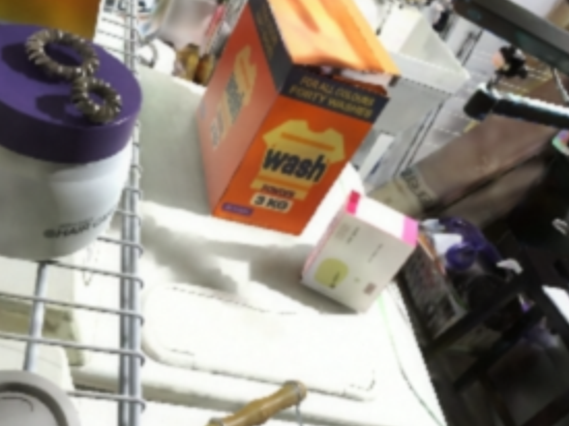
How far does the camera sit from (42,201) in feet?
0.96

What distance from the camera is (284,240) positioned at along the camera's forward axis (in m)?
0.96

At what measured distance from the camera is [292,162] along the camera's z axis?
876mm

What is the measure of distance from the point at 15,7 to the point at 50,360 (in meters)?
0.30

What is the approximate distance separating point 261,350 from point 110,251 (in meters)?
0.22

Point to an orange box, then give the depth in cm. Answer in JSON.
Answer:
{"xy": [259, 112], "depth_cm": 83.3}

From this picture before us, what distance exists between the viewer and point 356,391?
31.42 inches

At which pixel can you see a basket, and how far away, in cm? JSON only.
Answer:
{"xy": [230, 424], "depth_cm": 51.6}

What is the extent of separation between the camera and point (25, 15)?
45.4cm

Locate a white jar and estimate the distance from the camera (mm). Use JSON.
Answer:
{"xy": [52, 224], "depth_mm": 305}

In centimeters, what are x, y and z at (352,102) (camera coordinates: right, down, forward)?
(8.7, -15.0, 82.7)

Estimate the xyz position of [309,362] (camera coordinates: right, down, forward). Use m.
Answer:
(0.027, 0.182, 0.790)

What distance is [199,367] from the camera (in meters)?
0.71

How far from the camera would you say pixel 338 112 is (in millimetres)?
833

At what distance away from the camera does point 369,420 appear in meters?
0.79
